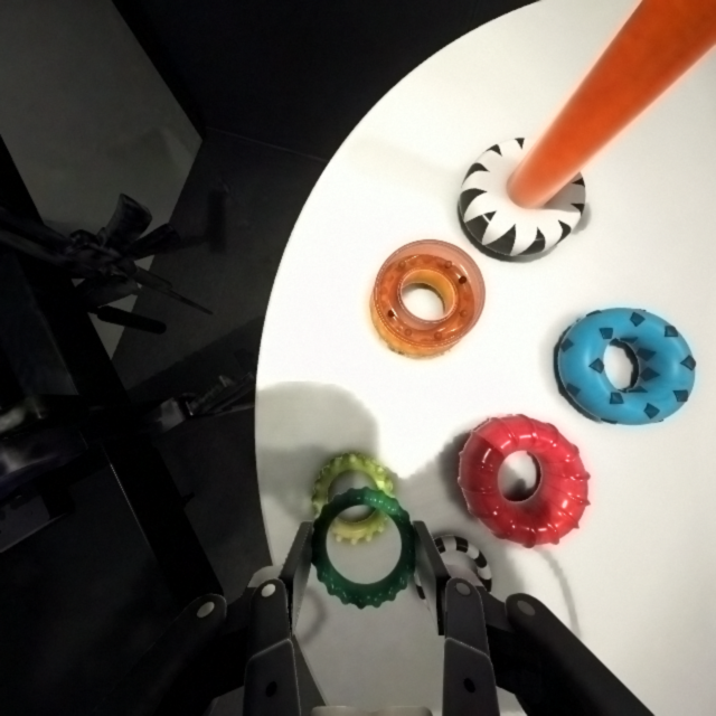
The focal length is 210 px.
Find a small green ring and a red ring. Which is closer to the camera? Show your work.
Small green ring: at (356, 591), depth ≈ 11.3 cm
Red ring: at (497, 442), depth ≈ 15.4 cm
Depths: 11.3 < 15.4
Answer: small green ring
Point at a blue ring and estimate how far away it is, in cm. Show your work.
Location: (641, 404)
Opposite edges: (627, 307), (627, 424)
Apparent span = 424 - 307 = 117 px
Real span ≈ 9.2 cm
Depth = focal length * real span / apparent span = 210 * 9.2 / 117 = 16.5 cm
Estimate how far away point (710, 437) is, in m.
0.180
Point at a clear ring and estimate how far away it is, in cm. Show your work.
Location: (448, 330)
Opposite edges: (373, 294), (485, 294)
Apparent span = 485 - 373 = 112 px
Real span ≈ 7.8 cm
Depth = focal length * real span / apparent span = 210 * 7.8 / 112 = 14.6 cm
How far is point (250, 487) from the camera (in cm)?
120.7
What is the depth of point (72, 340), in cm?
19.7
